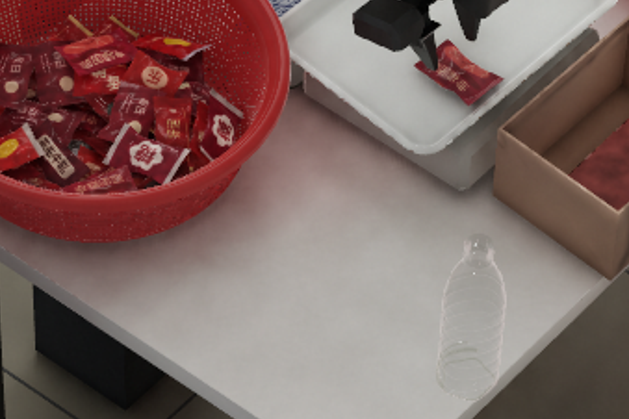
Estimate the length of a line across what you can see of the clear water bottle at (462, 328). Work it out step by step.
Actual size: about 5.7 cm
Opposite edges: (439, 326), (502, 332)
Size in the image = sqrt((502 - 439)^2 + (332 - 326)^2) = 63 px
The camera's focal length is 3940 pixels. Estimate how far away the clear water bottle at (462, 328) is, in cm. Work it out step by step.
Depth = focal length * actual size / size in the image = 3940 * 5.7 / 63 = 356.5 cm
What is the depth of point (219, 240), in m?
3.762
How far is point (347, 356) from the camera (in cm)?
368.3
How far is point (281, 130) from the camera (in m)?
3.858
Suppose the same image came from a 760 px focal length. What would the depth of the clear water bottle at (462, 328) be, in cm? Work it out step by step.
Depth = focal length * actual size / size in the image = 760 * 5.7 / 63 = 68.8 cm
